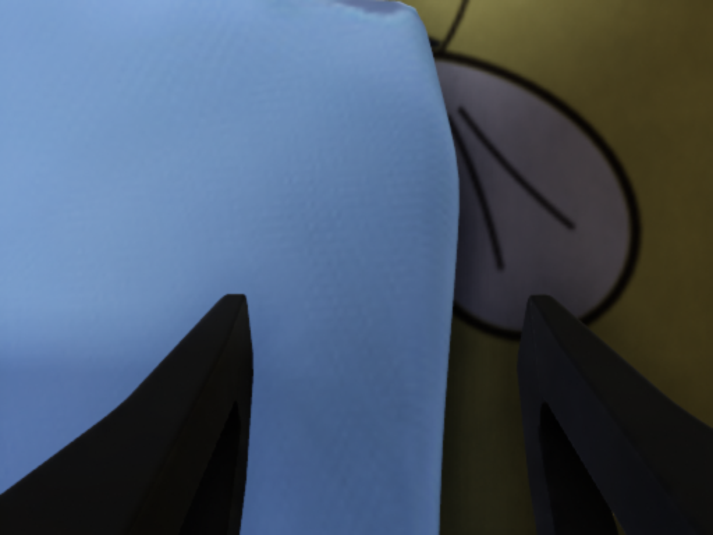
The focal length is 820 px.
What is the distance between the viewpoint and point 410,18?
0.130 metres

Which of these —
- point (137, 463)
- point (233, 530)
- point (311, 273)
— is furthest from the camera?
point (311, 273)

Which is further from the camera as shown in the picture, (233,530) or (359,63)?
(359,63)

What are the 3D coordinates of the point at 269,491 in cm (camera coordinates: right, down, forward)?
(-1.2, 3.2, 11.7)

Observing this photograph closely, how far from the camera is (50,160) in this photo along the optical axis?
130 mm

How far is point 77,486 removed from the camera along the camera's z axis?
66 mm

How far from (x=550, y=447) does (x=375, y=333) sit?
30mm

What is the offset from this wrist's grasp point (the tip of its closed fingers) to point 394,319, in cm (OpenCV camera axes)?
(0.1, -0.1, 0.4)

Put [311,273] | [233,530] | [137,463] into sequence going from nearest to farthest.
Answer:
[137,463] < [233,530] < [311,273]

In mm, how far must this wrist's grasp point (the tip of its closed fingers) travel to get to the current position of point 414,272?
10

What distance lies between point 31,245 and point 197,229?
0.089 feet

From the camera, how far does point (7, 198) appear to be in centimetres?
13.0

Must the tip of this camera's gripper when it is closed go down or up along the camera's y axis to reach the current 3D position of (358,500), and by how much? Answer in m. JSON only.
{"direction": "down", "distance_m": 0.024}

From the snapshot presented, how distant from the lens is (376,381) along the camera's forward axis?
4.65 inches

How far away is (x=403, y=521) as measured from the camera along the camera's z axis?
114 mm

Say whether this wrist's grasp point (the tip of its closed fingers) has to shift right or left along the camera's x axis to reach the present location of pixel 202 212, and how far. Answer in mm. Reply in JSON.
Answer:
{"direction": "left", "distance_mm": 28}

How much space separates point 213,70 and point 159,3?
0.014m

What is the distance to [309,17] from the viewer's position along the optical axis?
12.9cm

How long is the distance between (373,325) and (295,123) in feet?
0.113

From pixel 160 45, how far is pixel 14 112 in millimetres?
26

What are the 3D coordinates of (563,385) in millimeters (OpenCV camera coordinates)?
(24, 13, 93)

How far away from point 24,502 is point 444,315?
0.234ft

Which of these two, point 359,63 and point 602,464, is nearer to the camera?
point 602,464

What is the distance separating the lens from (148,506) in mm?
66

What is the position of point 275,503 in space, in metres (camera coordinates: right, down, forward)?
(-0.012, 0.034, 0.116)

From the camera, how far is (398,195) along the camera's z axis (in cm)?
12.4
